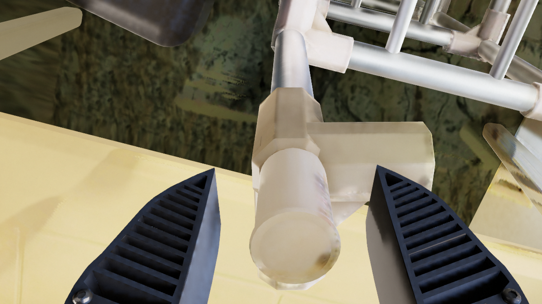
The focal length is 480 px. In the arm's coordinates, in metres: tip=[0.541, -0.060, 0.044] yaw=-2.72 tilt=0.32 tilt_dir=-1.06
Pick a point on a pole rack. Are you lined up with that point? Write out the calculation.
Pole rack: pixel (314, 40)
Going straight down, the gripper lands at: (295, 177)
Offset right in the picture ≈ 0.010 m
Offset up in the picture ≈ 0.010 m
Picture right, in the arm's axes = (cos(yaw), sin(yaw)) = (cos(-2.72), sin(-2.72)) = (-0.912, -0.409)
Picture up, in the arm's axes = (-sin(yaw), cos(yaw)) = (0.409, -0.912)
Move = offset right * picture right + offset up * picture up = 0.010 * (-0.912, -0.409) + 0.010 * (0.409, -0.912) = (-0.005, -0.013) m
Target = tip + move = (0.541, -0.060) + (-0.005, -0.013) = (0.536, -0.073) m
Distance to move = sqrt((-0.005)^2 + (-0.013)^2) = 0.014 m
Lined up (within 0.02 m)? 0.014 < 0.02, so yes
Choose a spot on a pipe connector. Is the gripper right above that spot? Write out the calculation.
Pipe connector: pixel (334, 164)
Going straight down, the gripper lands at: (295, 177)
Offset right in the picture ≈ 0.013 m
Offset up in the picture ≈ 0.004 m
Picture right, in the arm's axes = (cos(yaw), sin(yaw)) = (cos(-2.72), sin(-2.72)) = (-0.912, -0.409)
Picture up, in the arm's axes = (-sin(yaw), cos(yaw)) = (0.409, -0.912)
Move = offset right * picture right + offset up * picture up = 0.013 * (-0.912, -0.409) + 0.004 * (0.409, -0.912) = (-0.010, -0.009) m
Target = tip + move = (0.541, -0.060) + (-0.010, -0.009) = (0.531, -0.069) m
Distance to move = sqrt((-0.010)^2 + (-0.009)^2) = 0.013 m
Lined up (within 0.02 m)? 0.013 < 0.02, so yes
